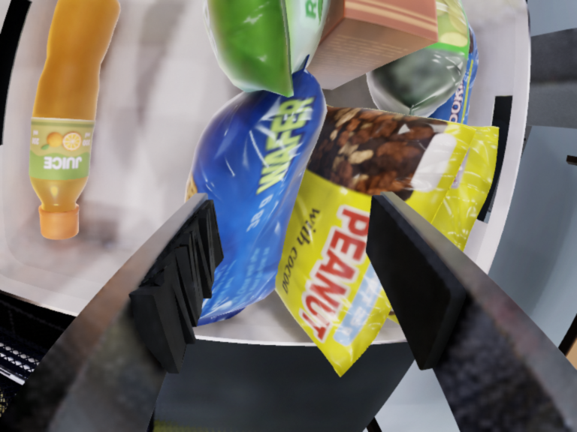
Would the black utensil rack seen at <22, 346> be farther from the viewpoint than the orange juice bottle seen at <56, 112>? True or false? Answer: true
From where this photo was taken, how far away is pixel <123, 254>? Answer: 18.2 cm
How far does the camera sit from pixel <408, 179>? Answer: 10.4 cm
